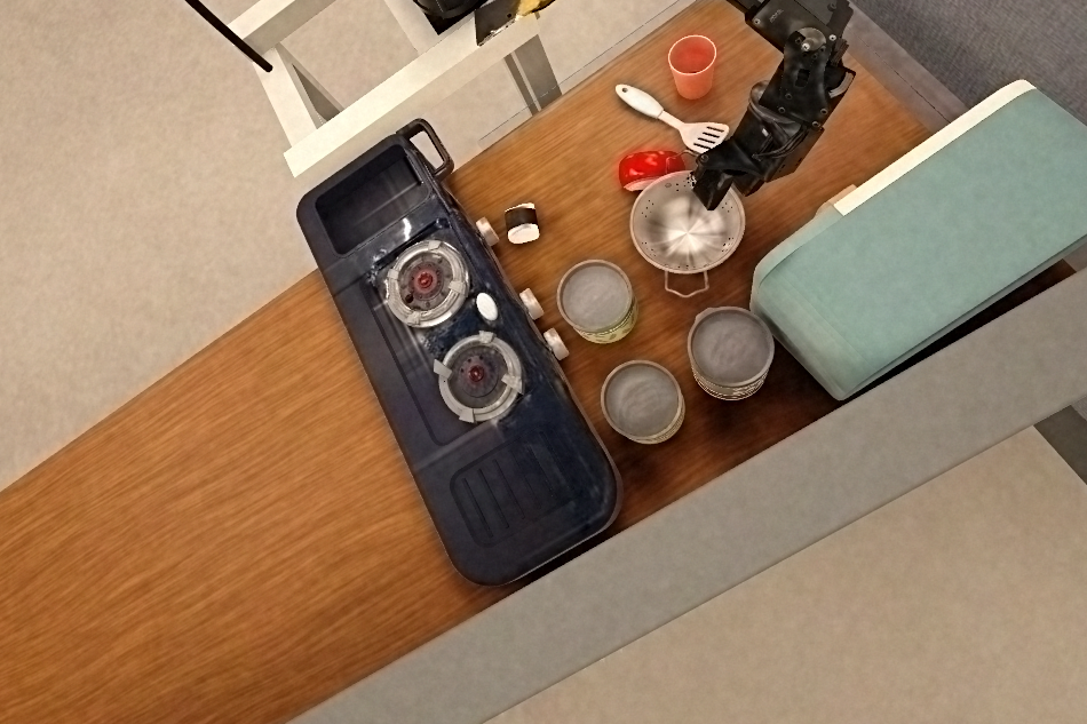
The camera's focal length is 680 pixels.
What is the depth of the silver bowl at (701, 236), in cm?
59.9
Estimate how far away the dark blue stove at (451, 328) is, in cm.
67.2
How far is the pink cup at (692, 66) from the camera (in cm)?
63.8
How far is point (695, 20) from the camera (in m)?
0.697
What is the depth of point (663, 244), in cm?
62.7
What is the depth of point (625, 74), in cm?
70.5
